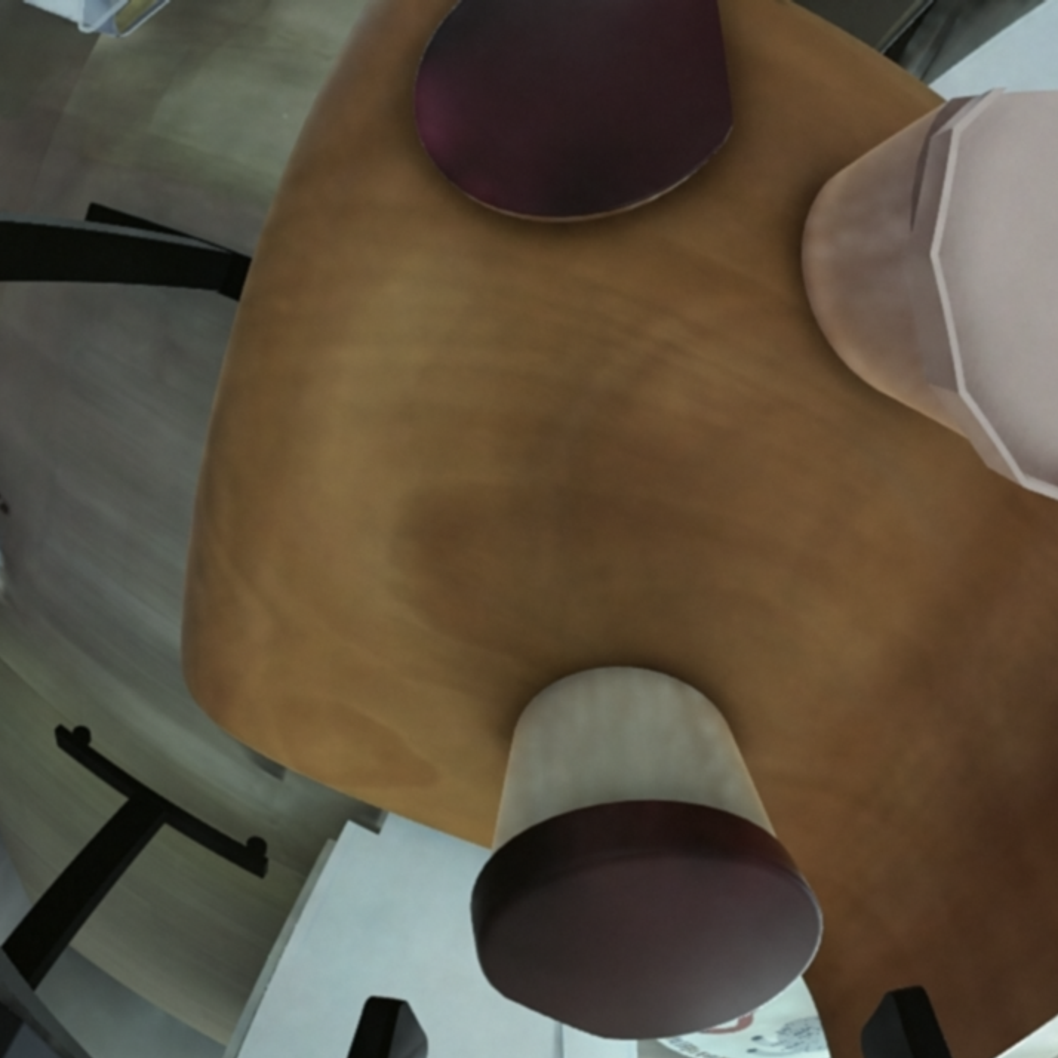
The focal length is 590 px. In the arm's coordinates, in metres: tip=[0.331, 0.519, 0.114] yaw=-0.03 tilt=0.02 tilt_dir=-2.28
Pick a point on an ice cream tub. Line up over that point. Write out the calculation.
Ice cream tub: at (993, 329)
Spot straight below the gripper: (642, 883)
Gap right in the image ≈ 0.061 m
Gap up in the image ≈ 0.119 m
Image right, in the arm's axes = (cos(yaw), sin(yaw)) = (cos(-0.03), sin(-0.03)) = (1.000, -0.030)
Image up, in the arm's axes = (-sin(yaw), cos(yaw)) = (0.030, 1.000)
Move = gap right · image right + gap up · image up = 0.061 · (1.000, -0.030) + 0.119 · (0.030, 1.000) = (0.065, 0.117) m
Goal = tip + move = (0.331, 0.519) + (0.065, 0.117) = (0.396, 0.636) m
Length of the move = √(0.065² + 0.117²) = 0.134 m
Lined up before the move (within 0.02 m)? 0.134 ≥ 0.02, so no
